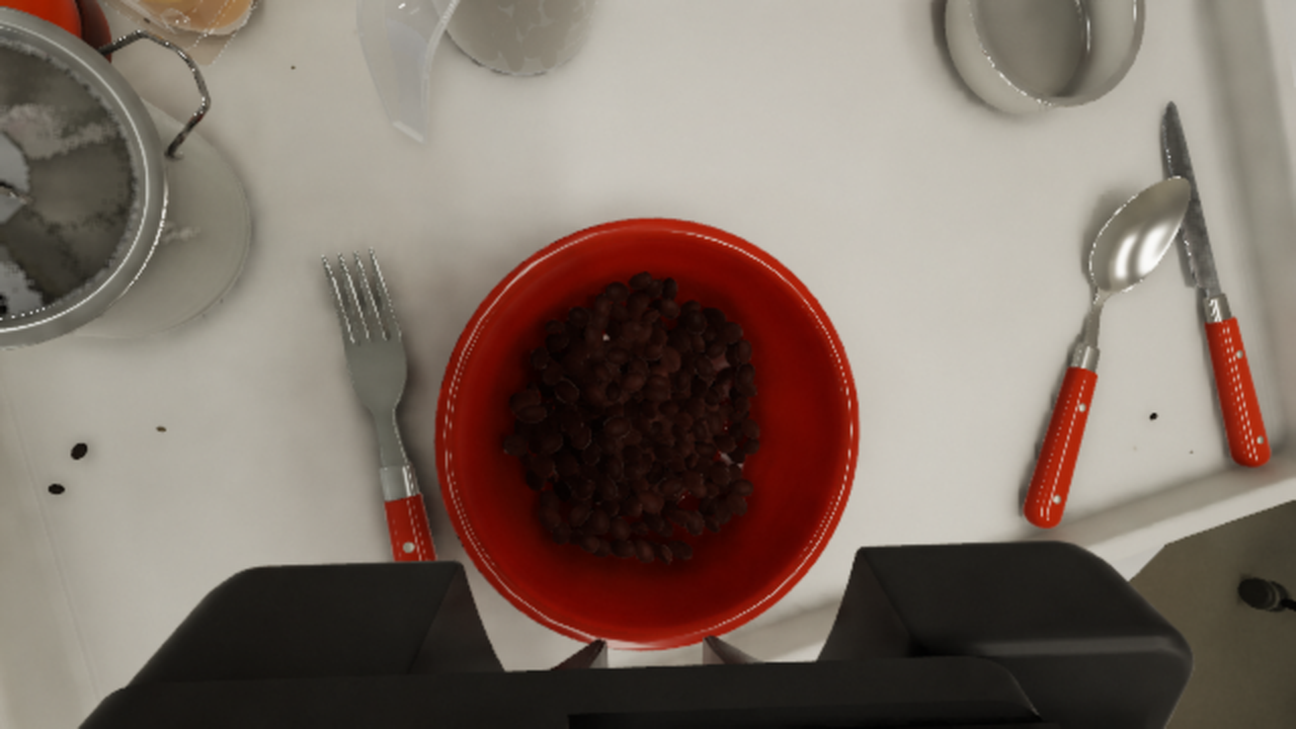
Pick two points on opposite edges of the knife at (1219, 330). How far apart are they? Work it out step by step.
True size ≈ 20.8 cm
Endpoints: (1164, 108), (1254, 467)
Size in the image = √((1254 − 1164)² + (467 − 108)²) = 370 px
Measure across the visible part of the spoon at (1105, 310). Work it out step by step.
True size ≈ 18.6 cm
Endpoints: (1023, 514), (1158, 182)
Size in the image = √((1158 − 1023)² + (514 − 182)²) = 358 px
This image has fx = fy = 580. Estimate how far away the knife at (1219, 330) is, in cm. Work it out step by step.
Depth = focal length × true size ÷ size in the image = 580 × 20.8 ÷ 370 = 32.6 cm
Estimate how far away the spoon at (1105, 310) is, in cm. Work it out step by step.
Depth = focal length × true size ÷ size in the image = 580 × 18.6 ÷ 358 = 30.1 cm
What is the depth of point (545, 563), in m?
0.233
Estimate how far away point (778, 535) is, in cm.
24.5
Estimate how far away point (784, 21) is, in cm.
28.6
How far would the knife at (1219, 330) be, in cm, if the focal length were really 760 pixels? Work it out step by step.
Depth = focal length × true size ÷ size in the image = 760 × 20.8 ÷ 370 = 42.7 cm
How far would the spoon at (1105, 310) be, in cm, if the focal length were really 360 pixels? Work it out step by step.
Depth = focal length × true size ÷ size in the image = 360 × 18.6 ÷ 358 = 18.7 cm
